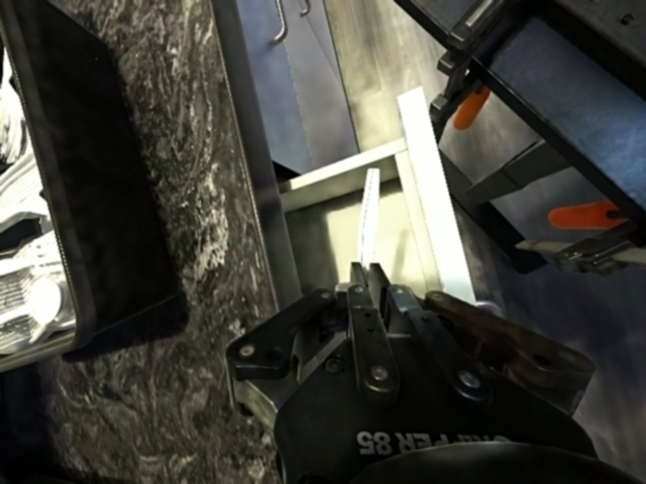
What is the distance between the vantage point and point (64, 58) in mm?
188

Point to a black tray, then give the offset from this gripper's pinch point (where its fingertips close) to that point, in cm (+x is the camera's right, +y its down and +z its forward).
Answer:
[63,84], offset (-23.5, -14.8, 1.2)

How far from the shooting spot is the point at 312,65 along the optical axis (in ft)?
1.724

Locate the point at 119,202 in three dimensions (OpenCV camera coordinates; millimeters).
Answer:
(-169, -33, 190)

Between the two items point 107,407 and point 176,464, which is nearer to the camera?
point 176,464

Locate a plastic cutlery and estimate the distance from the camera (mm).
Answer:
[6,127], 254 mm

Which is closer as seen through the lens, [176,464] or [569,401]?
[569,401]

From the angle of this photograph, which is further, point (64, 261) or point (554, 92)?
point (554, 92)

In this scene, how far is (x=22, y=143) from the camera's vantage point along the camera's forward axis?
0.243 m

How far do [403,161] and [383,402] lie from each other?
196 millimetres

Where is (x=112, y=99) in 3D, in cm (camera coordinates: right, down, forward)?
(-20.0, -13.6, 21.8)

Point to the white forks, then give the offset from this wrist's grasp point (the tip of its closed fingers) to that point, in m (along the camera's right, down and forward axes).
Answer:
(26,160), offset (-0.317, -0.102, 0.053)

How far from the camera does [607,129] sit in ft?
0.513

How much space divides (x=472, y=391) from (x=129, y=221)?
24.9cm

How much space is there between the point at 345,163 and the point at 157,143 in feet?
0.593

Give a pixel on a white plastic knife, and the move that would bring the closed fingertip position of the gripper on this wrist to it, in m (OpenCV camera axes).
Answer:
(371, 202), offset (0.002, -0.050, -0.019)

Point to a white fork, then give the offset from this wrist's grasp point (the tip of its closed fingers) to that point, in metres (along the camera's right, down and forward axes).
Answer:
(38,266), offset (-0.240, -0.005, 0.001)

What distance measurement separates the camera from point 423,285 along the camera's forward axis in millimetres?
297

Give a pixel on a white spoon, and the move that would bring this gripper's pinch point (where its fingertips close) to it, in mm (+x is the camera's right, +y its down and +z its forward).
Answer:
(48,289), offset (-247, 14, 13)

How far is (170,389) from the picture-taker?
0.228 meters

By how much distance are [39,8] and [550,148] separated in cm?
57.4

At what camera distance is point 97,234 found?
0.167 meters

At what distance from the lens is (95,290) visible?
0.509ft
